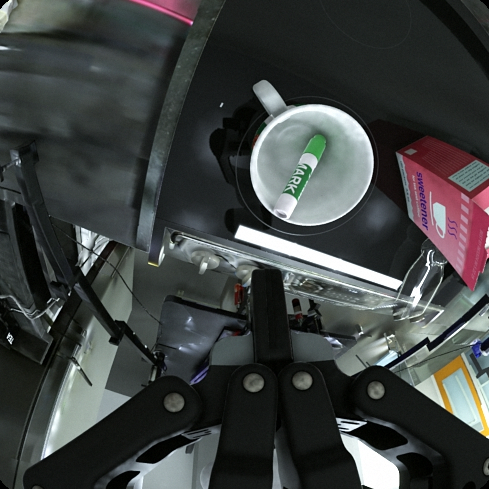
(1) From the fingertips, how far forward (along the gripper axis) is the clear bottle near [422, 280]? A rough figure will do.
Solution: Approx. 18 centimetres.
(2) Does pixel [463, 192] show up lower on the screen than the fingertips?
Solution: No.
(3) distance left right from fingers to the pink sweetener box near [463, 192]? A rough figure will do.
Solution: 21 centimetres right, approximately.
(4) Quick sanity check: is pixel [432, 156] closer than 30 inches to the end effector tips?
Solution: Yes.
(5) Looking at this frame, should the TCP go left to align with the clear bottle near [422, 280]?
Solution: No.
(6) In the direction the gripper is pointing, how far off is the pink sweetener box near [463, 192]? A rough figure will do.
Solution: 9 centimetres ahead.
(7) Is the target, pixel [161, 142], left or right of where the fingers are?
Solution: Pixel [161, 142]? left.
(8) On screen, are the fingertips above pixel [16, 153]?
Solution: No.
